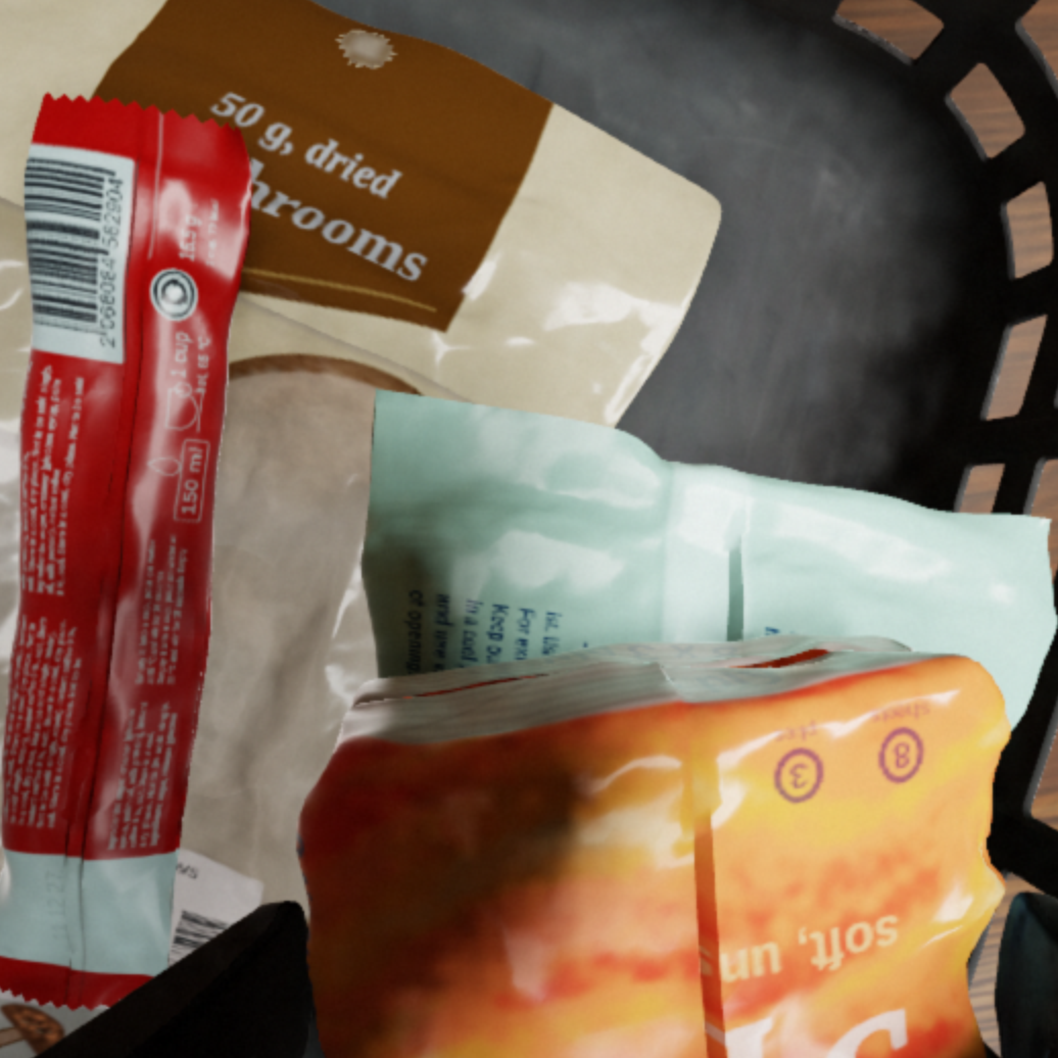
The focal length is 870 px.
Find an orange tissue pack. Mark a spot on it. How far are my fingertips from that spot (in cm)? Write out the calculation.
Where the fingertips would meet: at (648, 952), depth ≈ 9.5 cm
Orange tissue pack: at (630, 893), depth ≈ 6.4 cm
Forward = object depth - fingertip depth = 6.4 - 9.5 = -3.1 cm
Right of the fingertips ≈ -0.1 cm
Down from the fingertips ≈ -1.7 cm
Distance = √(forward² + right² + down²) = √((-3.1)² + (-0.1)² + (-1.7)²) = 3.5 cm
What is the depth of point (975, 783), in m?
0.07
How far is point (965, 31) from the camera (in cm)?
16.3
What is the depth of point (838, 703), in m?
0.07
